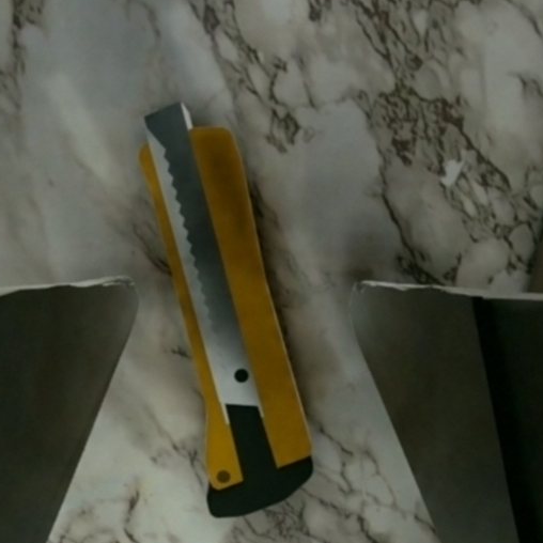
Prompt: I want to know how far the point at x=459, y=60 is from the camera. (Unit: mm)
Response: 95 mm

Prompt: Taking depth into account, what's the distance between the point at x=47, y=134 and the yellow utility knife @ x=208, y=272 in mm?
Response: 72 mm

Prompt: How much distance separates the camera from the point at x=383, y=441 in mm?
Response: 127 mm

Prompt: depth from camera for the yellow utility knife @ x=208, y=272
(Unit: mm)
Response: 89 mm

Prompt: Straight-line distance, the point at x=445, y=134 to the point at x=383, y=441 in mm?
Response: 114 mm

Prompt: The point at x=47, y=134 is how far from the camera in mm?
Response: 88 mm

